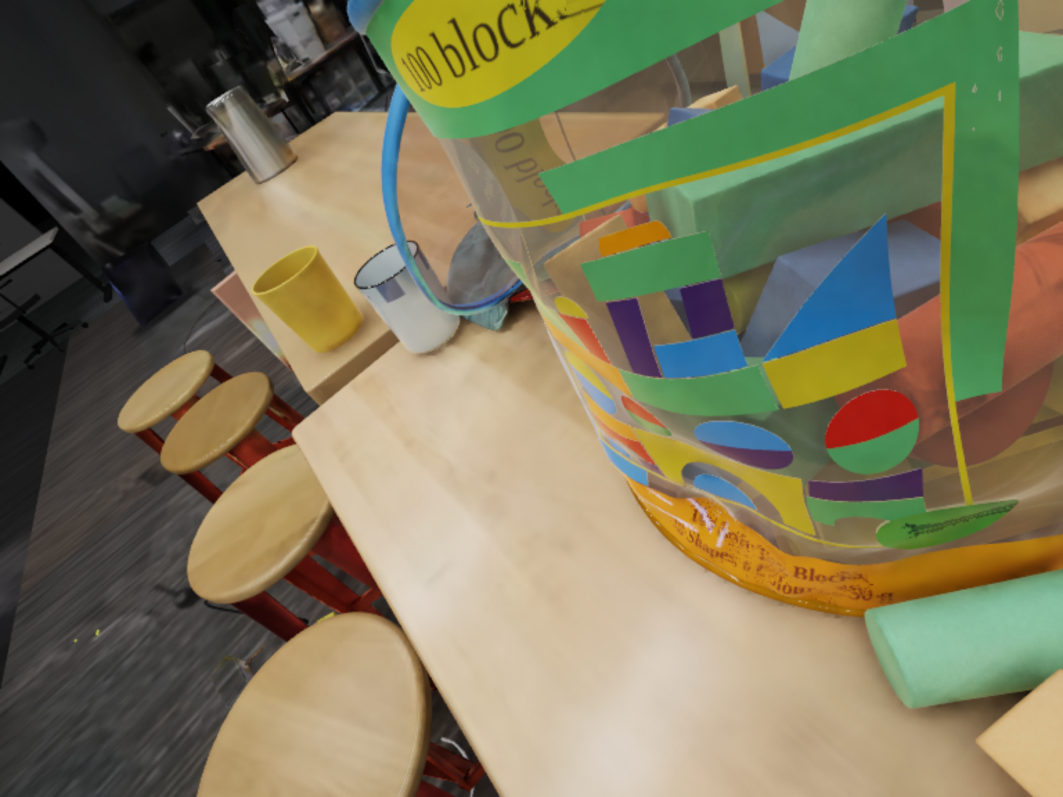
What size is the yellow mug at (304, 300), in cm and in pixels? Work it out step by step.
Real size: about 12.8 cm
Opposite edges: (278, 260), (336, 347)
Apparent size = sqrt((336 - 278)^2 + (347 - 260)^2) = 105 px
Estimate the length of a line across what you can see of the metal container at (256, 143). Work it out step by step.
Real size: about 13.9 cm
Opposite edges: (231, 147), (271, 121)
Apparent size = sqrt((271 - 231)^2 + (147 - 121)^2) = 48 px
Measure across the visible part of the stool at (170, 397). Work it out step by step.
Real size: about 33.4 cm
Opposite edges: (135, 435), (211, 355)
Apparent size = sqrt((211 - 135)^2 + (435 - 355)^2) = 110 px
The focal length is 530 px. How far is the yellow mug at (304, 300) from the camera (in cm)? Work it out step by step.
Distance = focal length * real size / apparent size = 530 * 12.8 / 105 = 64.6 cm
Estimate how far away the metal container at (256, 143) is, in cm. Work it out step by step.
Distance = focal length * real size / apparent size = 530 * 13.9 / 48 = 153.5 cm
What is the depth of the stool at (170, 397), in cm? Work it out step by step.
Distance = focal length * real size / apparent size = 530 * 33.4 / 110 = 160.9 cm
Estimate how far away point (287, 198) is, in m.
1.335
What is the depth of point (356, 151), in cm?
137.5
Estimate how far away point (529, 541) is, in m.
0.351
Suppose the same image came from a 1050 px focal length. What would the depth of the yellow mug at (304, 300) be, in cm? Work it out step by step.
Distance = focal length * real size / apparent size = 1050 * 12.8 / 105 = 128.0 cm
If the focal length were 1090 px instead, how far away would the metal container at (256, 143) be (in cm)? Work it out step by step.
Distance = focal length * real size / apparent size = 1090 * 13.9 / 48 = 315.6 cm
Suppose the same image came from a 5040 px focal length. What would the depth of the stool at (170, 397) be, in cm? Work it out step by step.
Distance = focal length * real size / apparent size = 5040 * 33.4 / 110 = 1530.3 cm
